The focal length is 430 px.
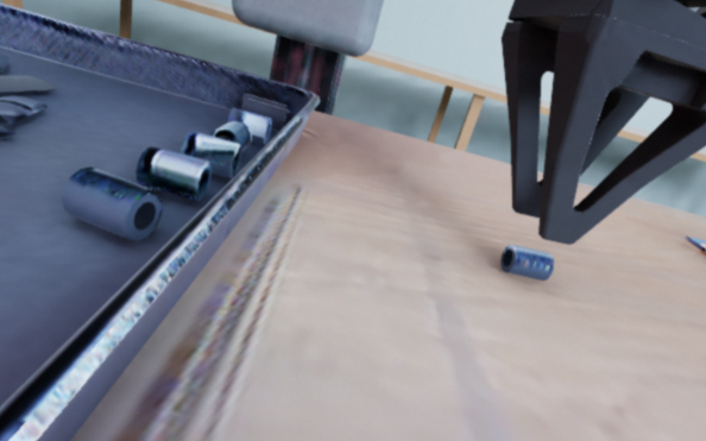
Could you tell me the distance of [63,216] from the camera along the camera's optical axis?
0.14m

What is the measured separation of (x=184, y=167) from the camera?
159 mm

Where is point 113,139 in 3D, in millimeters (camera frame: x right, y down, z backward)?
(-111, -37, -205)

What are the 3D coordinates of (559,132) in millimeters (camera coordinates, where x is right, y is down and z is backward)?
(69, -29, -144)

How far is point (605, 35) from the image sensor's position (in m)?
0.12

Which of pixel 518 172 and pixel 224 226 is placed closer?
pixel 224 226

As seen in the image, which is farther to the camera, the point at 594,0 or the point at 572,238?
the point at 572,238

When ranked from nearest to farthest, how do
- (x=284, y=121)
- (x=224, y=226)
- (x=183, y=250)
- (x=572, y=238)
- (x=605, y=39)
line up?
(x=183, y=250) < (x=605, y=39) < (x=224, y=226) < (x=572, y=238) < (x=284, y=121)

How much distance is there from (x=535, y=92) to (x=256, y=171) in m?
0.12

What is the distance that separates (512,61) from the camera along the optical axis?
175 mm

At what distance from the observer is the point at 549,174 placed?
154mm

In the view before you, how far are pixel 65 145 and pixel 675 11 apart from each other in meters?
0.22

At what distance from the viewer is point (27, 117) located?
20.3 cm

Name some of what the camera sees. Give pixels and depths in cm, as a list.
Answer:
- hollow grey cylinder [109, 194]: 12.6 cm
- curved grey plate [7, 107]: 19.3 cm

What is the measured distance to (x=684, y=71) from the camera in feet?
0.44

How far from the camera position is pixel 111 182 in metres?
0.13

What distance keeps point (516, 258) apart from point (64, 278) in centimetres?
15.7

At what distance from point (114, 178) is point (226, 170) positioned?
62mm
